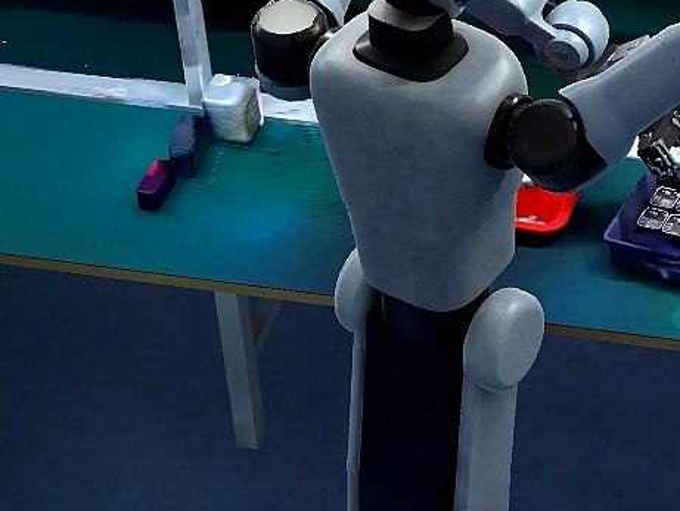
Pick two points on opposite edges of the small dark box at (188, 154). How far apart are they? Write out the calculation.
Physical size ≈ 9.9 cm
Edges: (188, 115), (188, 178)
Size in the image = 178 − 115 = 63 px
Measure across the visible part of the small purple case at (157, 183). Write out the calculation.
Physical size ≈ 9.0 cm
Edges: (141, 209), (172, 161)
Size in the image = √((172 − 141)² + (209 − 161)²) = 57 px
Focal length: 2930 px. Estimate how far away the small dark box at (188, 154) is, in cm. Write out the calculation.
Depth = focal length × physical size ÷ size in the image = 2930 × 9.9 ÷ 63 = 460.4 cm
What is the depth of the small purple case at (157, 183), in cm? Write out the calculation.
Depth = focal length × physical size ÷ size in the image = 2930 × 9.0 ÷ 57 = 462.6 cm
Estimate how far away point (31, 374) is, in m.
5.219
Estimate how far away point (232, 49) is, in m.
4.700
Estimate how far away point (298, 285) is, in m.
4.254
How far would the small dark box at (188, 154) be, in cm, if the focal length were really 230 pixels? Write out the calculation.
Depth = focal length × physical size ÷ size in the image = 230 × 9.9 ÷ 63 = 36.1 cm
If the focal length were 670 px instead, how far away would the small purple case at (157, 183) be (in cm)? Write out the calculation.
Depth = focal length × physical size ÷ size in the image = 670 × 9.0 ÷ 57 = 105.8 cm
